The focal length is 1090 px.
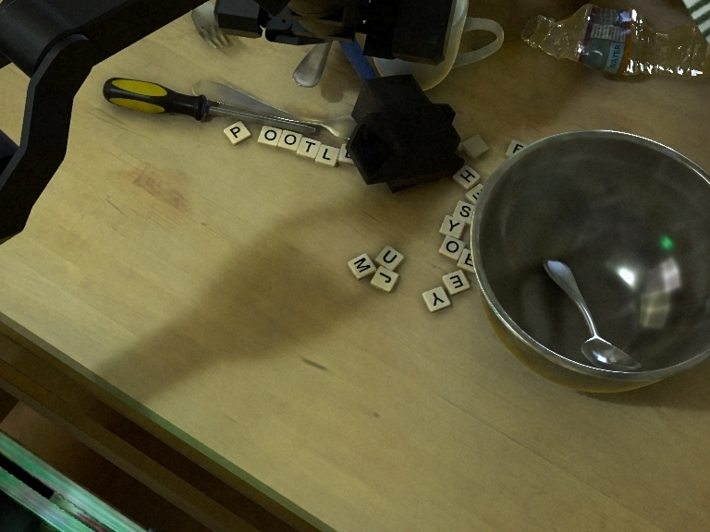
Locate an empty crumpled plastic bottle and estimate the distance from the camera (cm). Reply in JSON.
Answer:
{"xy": [689, 51], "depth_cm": 100.6}

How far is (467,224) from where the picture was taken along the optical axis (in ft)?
3.180

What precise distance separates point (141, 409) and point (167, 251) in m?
0.141

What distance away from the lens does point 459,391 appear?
897 mm

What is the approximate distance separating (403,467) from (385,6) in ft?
1.187

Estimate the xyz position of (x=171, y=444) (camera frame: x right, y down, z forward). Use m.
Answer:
(-0.252, 0.246, 1.487)

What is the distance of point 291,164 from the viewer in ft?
3.252

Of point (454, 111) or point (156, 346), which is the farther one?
point (454, 111)

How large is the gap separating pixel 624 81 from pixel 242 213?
392 mm

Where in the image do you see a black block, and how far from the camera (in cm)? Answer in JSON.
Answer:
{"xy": [396, 130], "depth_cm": 93.3}

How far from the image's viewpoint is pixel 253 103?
3.331ft

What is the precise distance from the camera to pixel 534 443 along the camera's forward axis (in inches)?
34.62

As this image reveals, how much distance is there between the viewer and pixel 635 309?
0.937m

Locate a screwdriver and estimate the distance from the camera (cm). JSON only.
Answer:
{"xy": [144, 93], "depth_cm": 98.9}

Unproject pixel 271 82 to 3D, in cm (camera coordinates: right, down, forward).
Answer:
(-8.0, -17.5, 103.3)

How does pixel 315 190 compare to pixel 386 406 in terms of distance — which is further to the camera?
pixel 315 190

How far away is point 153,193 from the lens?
0.971m

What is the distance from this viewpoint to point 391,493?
33.64 inches

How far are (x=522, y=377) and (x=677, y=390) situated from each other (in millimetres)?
128

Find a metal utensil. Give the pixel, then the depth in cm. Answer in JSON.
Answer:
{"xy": [229, 94], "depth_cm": 101.8}

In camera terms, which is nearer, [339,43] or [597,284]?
[597,284]
